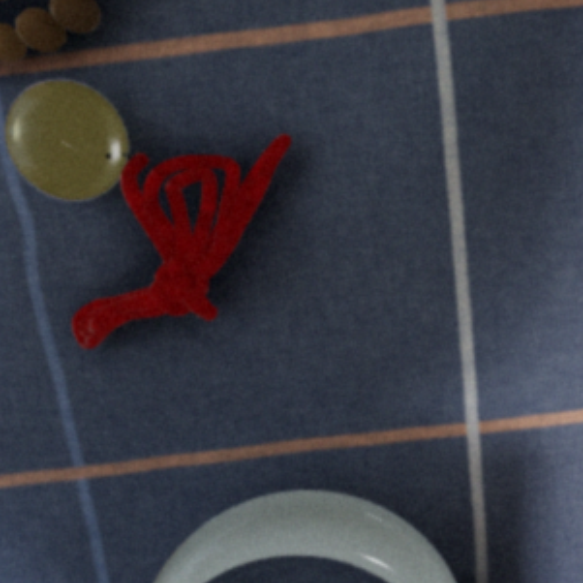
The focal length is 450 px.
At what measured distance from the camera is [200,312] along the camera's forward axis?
0.098 m

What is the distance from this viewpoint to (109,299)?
0.110 meters

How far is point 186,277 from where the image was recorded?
9.2 cm

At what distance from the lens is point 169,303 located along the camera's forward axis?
97mm

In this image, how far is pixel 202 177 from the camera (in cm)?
9.1

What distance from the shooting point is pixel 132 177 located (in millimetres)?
93

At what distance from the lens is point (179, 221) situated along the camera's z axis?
0.092 metres
